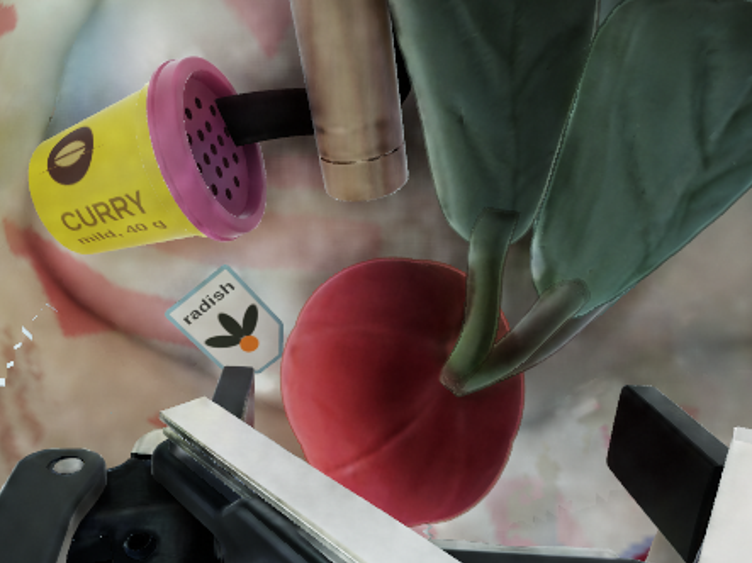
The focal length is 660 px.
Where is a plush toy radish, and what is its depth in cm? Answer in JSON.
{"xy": [433, 350], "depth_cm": 19.0}
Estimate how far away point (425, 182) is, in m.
0.216
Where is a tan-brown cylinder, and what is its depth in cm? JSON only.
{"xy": [347, 70], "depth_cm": 17.2}
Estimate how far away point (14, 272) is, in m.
0.225
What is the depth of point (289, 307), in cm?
24.7
